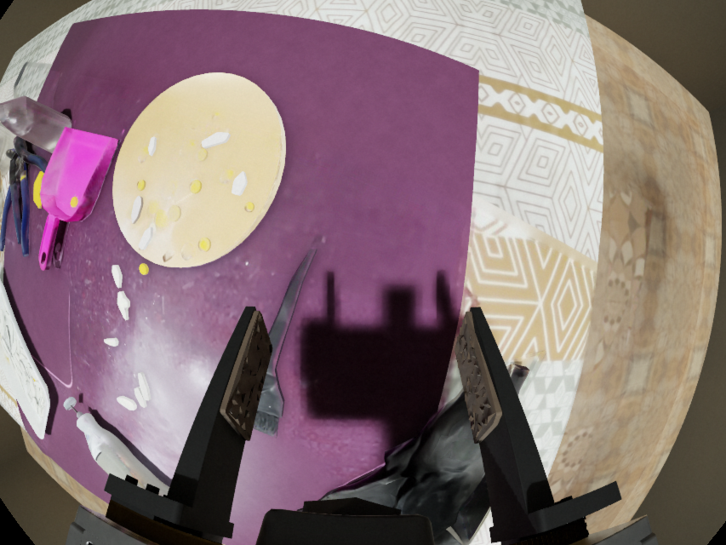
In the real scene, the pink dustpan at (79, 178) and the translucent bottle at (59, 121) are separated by 11 cm, point to point.
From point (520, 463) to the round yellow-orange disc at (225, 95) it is 34 cm.
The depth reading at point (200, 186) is 24 cm.
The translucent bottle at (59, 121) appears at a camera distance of 23 cm.
